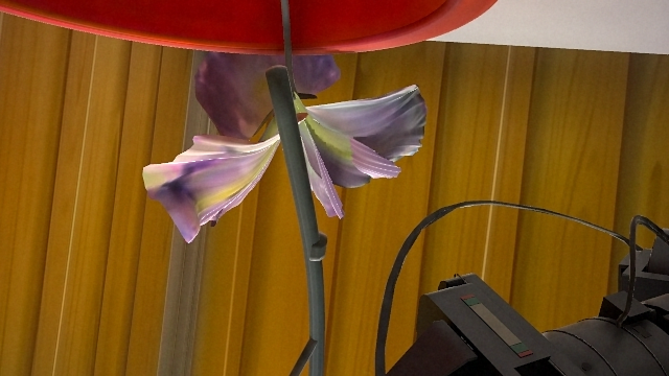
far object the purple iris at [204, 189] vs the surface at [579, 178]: The surface at [579, 178].
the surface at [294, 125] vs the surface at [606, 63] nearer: The surface at [294, 125].
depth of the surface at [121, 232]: 769 mm.
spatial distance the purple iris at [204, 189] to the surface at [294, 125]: 167 mm.
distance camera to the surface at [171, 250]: 919 mm.
